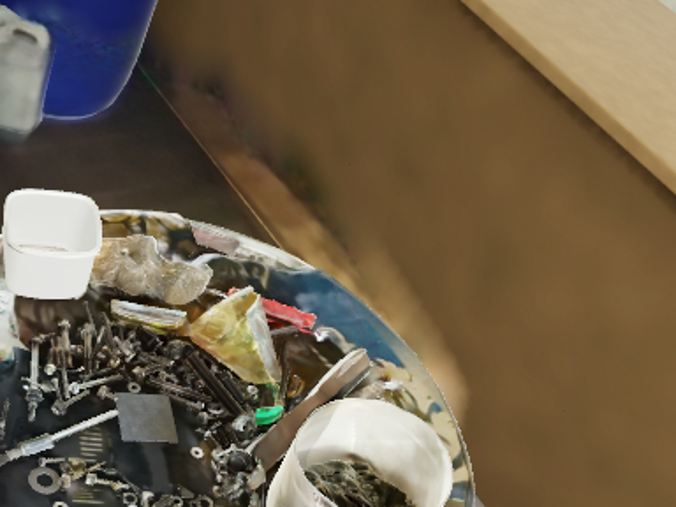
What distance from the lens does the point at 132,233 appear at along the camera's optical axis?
1243 mm

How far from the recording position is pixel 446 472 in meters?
1.003

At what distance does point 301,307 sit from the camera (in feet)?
4.156

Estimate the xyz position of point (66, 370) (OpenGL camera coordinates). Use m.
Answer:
(-0.265, -0.114, -1.046)

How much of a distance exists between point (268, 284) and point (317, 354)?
10.5 centimetres

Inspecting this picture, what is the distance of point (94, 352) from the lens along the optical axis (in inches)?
42.81

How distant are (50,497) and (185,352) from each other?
22.8cm

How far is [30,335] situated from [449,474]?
1.425ft

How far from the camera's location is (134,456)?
1.007 meters

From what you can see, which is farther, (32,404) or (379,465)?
(379,465)

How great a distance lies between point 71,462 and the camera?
0.971m

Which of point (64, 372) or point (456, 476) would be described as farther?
point (456, 476)

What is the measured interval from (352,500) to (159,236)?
0.433m

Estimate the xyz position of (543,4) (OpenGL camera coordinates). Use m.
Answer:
(0.431, 0.524, -2.286)

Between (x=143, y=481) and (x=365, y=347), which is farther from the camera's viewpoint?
(x=365, y=347)

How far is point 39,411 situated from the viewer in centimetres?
100.2

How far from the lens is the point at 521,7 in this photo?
7.296ft
